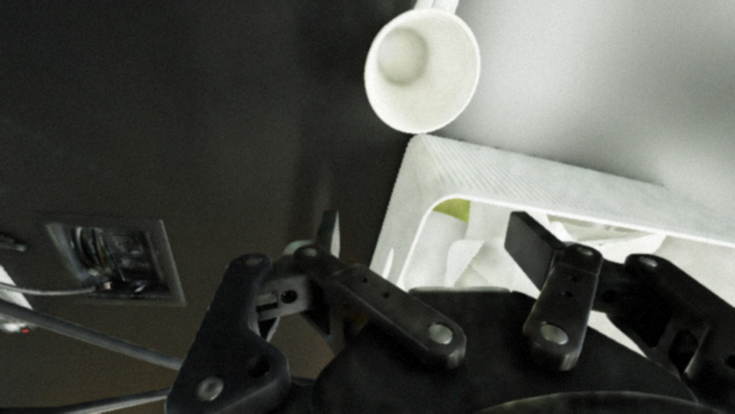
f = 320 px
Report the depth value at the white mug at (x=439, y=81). 0.284 meters
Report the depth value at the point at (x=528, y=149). 0.376 meters
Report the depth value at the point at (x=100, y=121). 0.336 meters
